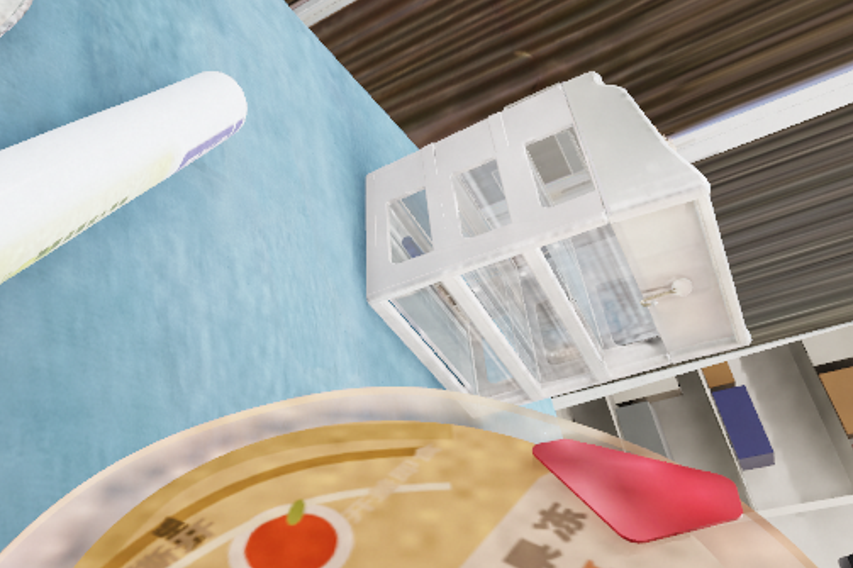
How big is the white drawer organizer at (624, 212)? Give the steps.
Actual span: about 24.6 cm
Opposite edges: (366, 290), (710, 197)
Apparent span = sqrt((710 - 366)^2 + (290 - 197)^2) = 356 px
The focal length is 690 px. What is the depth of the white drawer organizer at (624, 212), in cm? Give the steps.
Depth = focal length * actual span / apparent span = 690 * 24.6 / 356 = 47.7 cm
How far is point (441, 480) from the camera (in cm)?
9.0
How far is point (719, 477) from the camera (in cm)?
8.7
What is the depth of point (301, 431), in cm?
10.4
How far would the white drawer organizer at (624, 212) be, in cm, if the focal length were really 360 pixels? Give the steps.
Depth = focal length * actual span / apparent span = 360 * 24.6 / 356 = 24.9 cm
